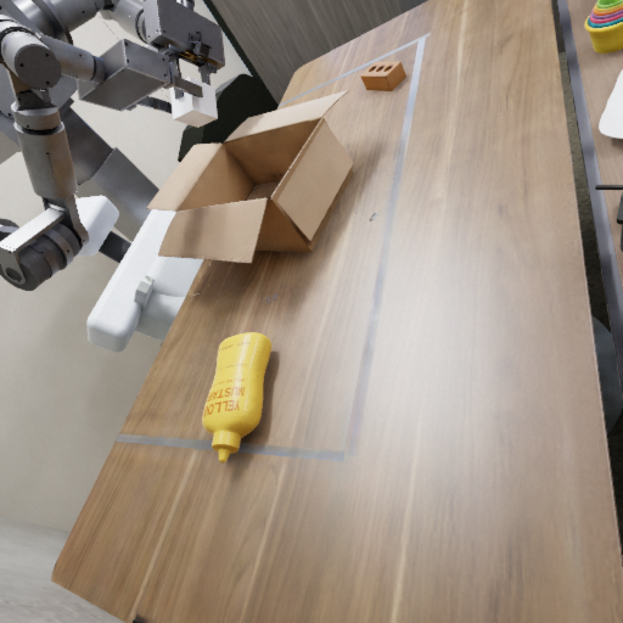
If I'm looking through this camera, how far away is the brown cardboard box seen at (x=270, y=175)? Answer in centimetres. ~97.6 centimeters
Are the camera and the surface at (x=313, y=206) separated by more than 100 centimeters? Answer yes or no. No
I need the actual distance from the surface at (x=363, y=104) to the brown cardboard box seen at (x=270, y=175), not the on-screen one. Answer in centimetres. ~28.4 centimeters
Kindly provide the distance between the surface at (x=579, y=286) and the surface at (x=286, y=22). Answer in centimetres. ~242.6 centimeters
From where this photo was taken, how far away is the surface at (x=363, y=104)? Answer in centimetres. ~99.6 centimeters
Is it the case that the surface at (x=284, y=17) is closer to the camera than the surface at (x=26, y=142)? Answer yes or no. No
the surface at (x=17, y=267) or the surface at (x=579, y=286) nearer to camera The surface at (x=579, y=286)
Find the distance between the surface at (x=286, y=22) and the camera. Answer in centimetres. ~227.4 centimeters
